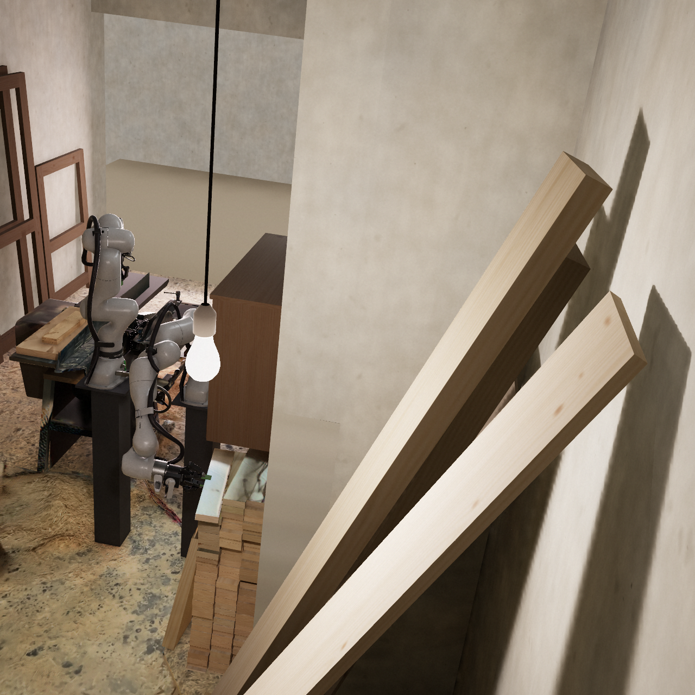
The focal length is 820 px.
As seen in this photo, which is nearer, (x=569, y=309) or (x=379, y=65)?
(x=569, y=309)

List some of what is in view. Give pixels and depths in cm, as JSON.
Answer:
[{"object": "wooden board", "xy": [447, 381], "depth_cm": 158.9}, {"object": "wooden plank", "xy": [208, 493], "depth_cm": 320.1}]

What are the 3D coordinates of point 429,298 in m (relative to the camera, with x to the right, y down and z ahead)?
(0.253, -0.150, 2.540)

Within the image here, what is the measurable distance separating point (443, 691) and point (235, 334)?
1610mm

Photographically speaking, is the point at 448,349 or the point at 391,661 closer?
the point at 448,349

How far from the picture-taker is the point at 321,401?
2745 mm

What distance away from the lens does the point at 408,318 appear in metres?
2.577

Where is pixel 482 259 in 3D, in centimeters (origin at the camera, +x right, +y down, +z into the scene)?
(40.5, -26.3, 246.4)

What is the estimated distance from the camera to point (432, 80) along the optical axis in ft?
7.492

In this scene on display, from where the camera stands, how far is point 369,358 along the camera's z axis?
2.654 metres

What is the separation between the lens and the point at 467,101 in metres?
2.292

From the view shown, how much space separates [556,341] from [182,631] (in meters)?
2.401

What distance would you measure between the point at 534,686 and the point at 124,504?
2.959 metres

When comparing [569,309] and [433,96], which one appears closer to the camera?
[569,309]

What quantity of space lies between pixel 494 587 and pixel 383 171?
1.268 m

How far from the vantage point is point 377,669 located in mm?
3175

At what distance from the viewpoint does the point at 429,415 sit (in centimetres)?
162.7

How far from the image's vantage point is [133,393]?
10.845 feet
